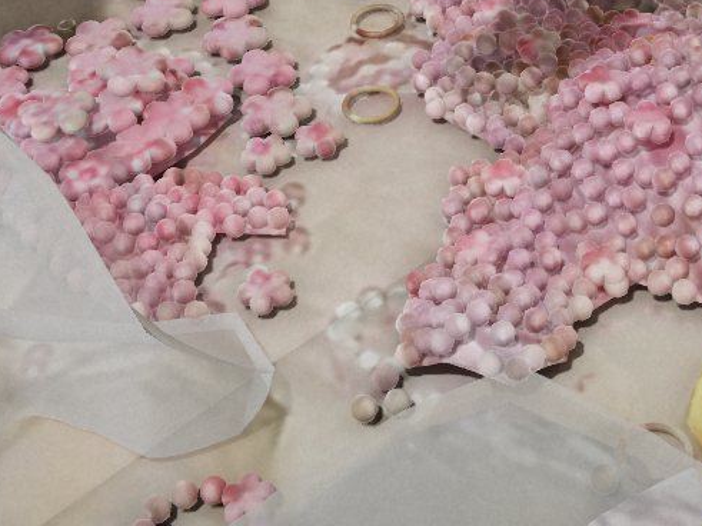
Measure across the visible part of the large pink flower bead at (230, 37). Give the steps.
True size ≈ 2.8 cm
Opposite edges: (201, 41), (268, 34)
Apparent size = √((268 - 201)² + (41 - 34)²) = 67 px
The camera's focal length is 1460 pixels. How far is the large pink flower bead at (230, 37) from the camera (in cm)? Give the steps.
Depth = focal length × true size / apparent size = 1460 × 2.8 / 67 = 61.0 cm
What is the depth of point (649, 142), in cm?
49.1
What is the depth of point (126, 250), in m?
0.504
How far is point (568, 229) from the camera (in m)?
0.488
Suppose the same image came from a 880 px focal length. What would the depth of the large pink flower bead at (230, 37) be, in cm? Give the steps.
Depth = focal length × true size / apparent size = 880 × 2.8 / 67 = 36.8 cm
